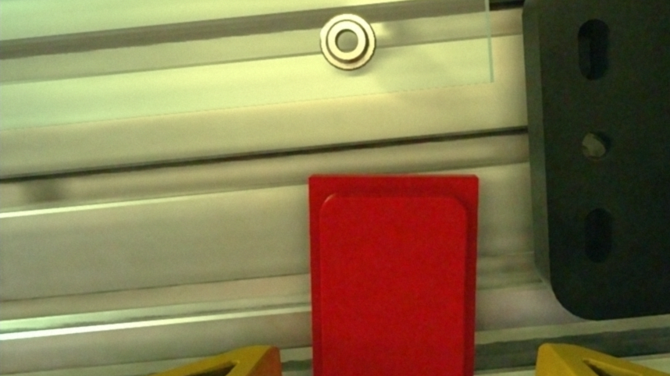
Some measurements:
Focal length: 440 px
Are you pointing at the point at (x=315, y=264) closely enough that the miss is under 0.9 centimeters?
no
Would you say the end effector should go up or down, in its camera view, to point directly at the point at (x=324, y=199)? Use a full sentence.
In image space, the end effector points at the point at (x=324, y=199) after moving up.
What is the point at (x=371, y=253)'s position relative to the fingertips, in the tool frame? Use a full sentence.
Reaching the point at (x=371, y=253) means the fingers travel 0.6 centimeters to the left, 1.7 centimeters up and 0.6 centimeters forward.
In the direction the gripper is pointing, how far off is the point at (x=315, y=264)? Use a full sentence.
Along where the gripper points, the separation between its tips and the point at (x=315, y=264) is 1.0 centimeters.
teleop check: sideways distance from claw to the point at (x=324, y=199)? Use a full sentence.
The lateral shift required before the jaws line up with the point at (x=324, y=199) is 1.5 centimeters to the left.
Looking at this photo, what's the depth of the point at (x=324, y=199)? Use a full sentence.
From the lens, the point at (x=324, y=199) is about 8.3 centimeters away.
